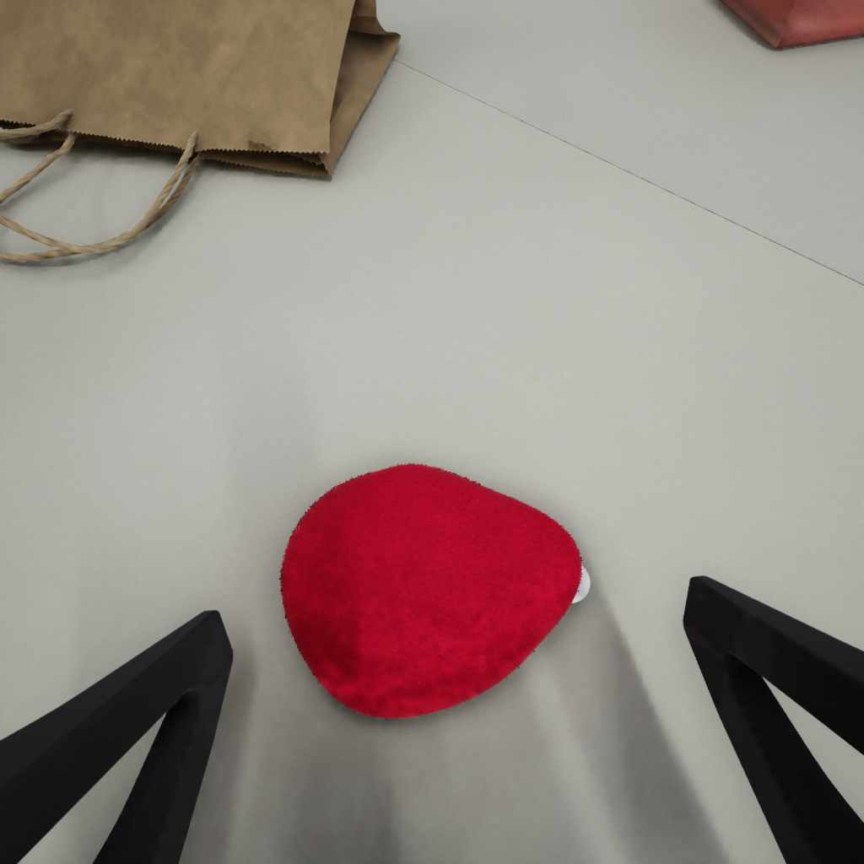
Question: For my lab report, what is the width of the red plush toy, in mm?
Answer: I'd put it at 64 mm.

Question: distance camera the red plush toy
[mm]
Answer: Looks like 105 mm.

